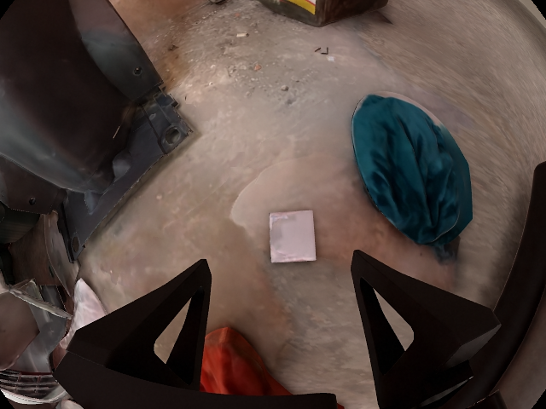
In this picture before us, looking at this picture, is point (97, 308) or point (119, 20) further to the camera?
point (97, 308)

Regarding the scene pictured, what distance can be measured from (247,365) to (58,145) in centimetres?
33.5

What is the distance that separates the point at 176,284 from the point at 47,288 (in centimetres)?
39.2

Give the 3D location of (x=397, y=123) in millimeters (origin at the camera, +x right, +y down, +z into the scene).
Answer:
(155, -102, 242)

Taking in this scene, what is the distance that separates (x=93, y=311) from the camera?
24.6 cm

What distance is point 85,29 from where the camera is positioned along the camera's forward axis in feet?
0.501

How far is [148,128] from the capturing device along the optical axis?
0.912 feet

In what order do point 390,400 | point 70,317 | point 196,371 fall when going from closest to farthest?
point 390,400 < point 196,371 < point 70,317

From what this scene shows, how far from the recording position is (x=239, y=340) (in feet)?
0.747

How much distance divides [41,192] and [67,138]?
5.89 inches

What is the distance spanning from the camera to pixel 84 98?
19.3cm

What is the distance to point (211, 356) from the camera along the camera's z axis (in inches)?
8.27

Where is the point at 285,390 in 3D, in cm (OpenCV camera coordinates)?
(1.6, 23.6, 22.0)

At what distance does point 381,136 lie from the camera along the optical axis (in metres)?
0.246

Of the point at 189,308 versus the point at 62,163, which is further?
the point at 62,163

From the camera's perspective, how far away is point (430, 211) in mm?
220

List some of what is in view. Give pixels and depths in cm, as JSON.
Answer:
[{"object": "teal cloth", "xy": [429, 205], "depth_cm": 22.3}]
